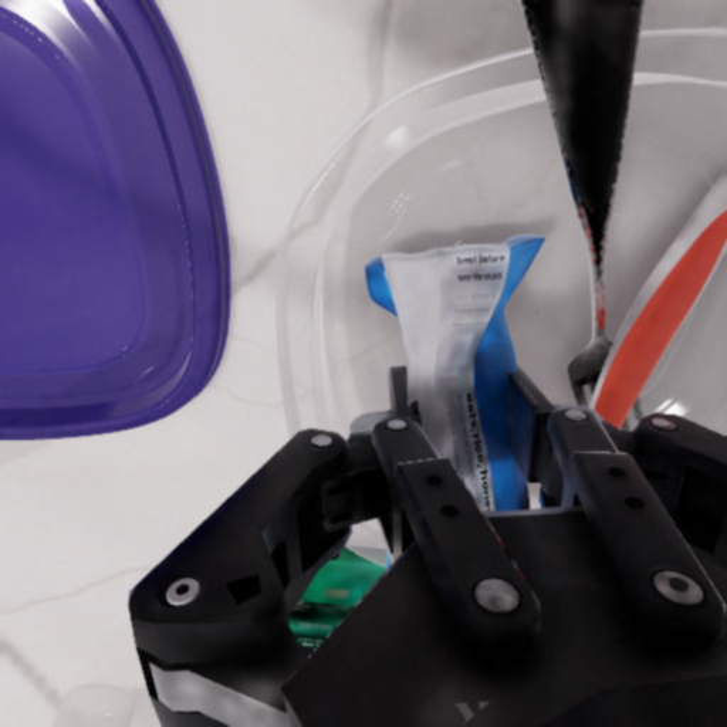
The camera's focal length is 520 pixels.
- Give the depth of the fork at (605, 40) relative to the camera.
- roughly 90 mm
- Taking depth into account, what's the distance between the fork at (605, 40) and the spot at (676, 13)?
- roughly 73 mm
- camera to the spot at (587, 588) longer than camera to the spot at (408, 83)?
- no
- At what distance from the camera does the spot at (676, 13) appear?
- roughly 138 mm
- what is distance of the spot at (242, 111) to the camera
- roughly 147 mm
